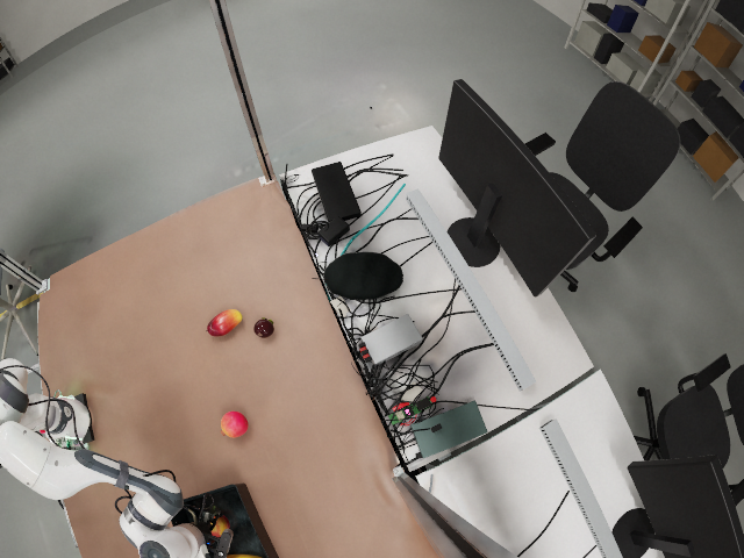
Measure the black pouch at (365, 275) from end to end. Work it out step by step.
Physical span ≈ 25.8 cm
Opposite edges: (323, 275), (403, 275)
Apparent span = 403 - 323 = 80 px
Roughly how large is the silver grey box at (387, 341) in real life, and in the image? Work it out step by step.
Physical span ≈ 18.2 cm
Opposite edges: (362, 355), (416, 327)
Apparent span = √((416 - 362)² + (355 - 327)²) = 61 px
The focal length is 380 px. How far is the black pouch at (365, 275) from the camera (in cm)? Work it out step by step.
Distance = focal length × physical span / apparent span = 380 × 25.8 / 80 = 122.5 cm
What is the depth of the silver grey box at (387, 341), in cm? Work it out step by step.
Distance = focal length × physical span / apparent span = 380 × 18.2 / 61 = 113.4 cm
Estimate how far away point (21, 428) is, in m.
0.456
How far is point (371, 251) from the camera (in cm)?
128.9
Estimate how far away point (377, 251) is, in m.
1.289
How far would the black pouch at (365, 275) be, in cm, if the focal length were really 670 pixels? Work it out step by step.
Distance = focal length × physical span / apparent span = 670 × 25.8 / 80 = 216.1 cm
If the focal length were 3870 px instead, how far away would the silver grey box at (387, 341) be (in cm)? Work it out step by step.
Distance = focal length × physical span / apparent span = 3870 × 18.2 / 61 = 1154.7 cm
